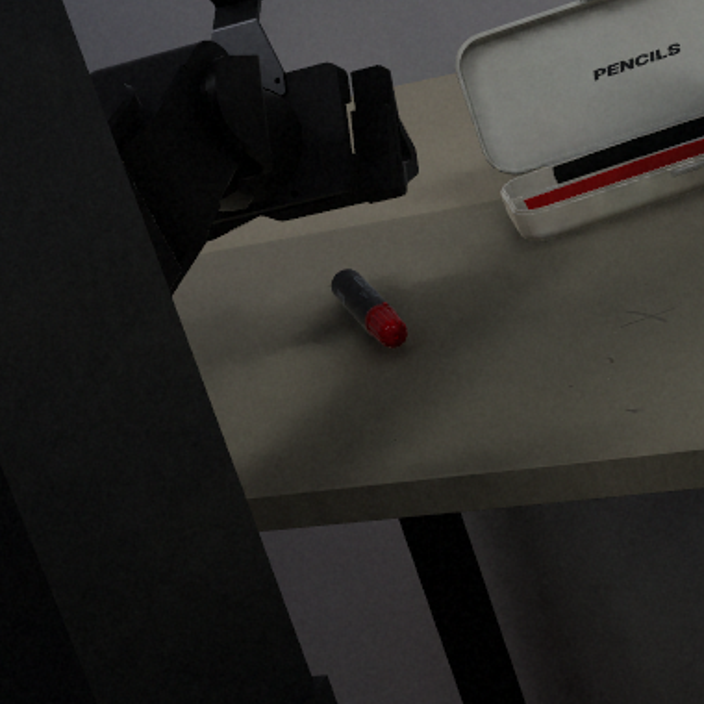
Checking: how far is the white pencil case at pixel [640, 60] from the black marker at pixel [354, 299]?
About 260 millimetres.

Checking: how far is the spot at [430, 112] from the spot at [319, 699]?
About 1102 millimetres.

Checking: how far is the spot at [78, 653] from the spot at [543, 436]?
About 463 millimetres.

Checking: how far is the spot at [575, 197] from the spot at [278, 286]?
About 202 millimetres.

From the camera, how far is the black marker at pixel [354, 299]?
Looks like 1083 millimetres.

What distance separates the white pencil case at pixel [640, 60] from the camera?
Roughly 1212 millimetres.

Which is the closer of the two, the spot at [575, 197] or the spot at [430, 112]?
It looks like the spot at [575, 197] is nearer.

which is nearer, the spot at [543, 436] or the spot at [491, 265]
the spot at [543, 436]

